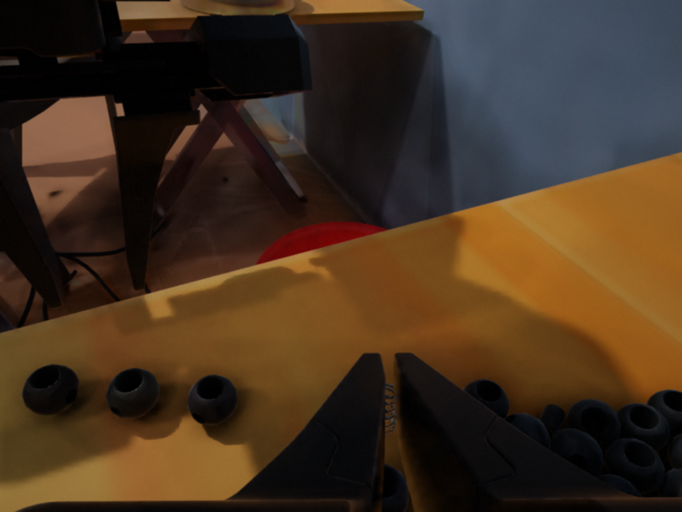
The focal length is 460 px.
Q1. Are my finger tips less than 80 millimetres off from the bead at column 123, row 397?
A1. No.

